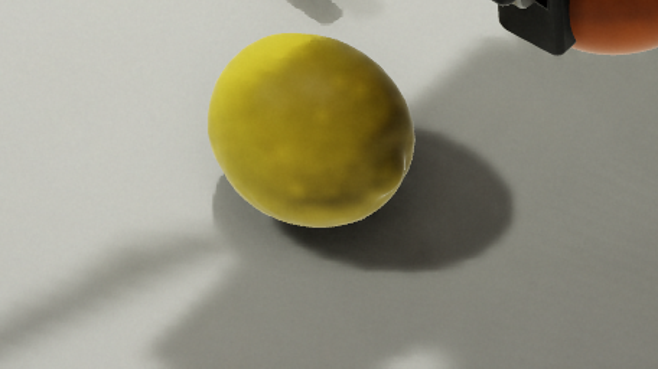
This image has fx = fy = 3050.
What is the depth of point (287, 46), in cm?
87.6
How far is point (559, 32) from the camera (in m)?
0.81
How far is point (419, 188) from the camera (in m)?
0.90
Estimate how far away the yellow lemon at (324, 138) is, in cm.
88.6
